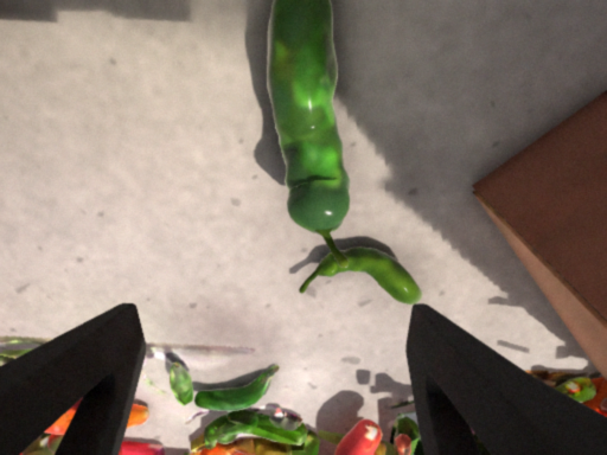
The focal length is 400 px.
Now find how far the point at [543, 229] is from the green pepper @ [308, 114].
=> about 11.3 cm
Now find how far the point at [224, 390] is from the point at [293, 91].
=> about 23.7 cm
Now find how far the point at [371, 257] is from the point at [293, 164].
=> about 8.0 cm
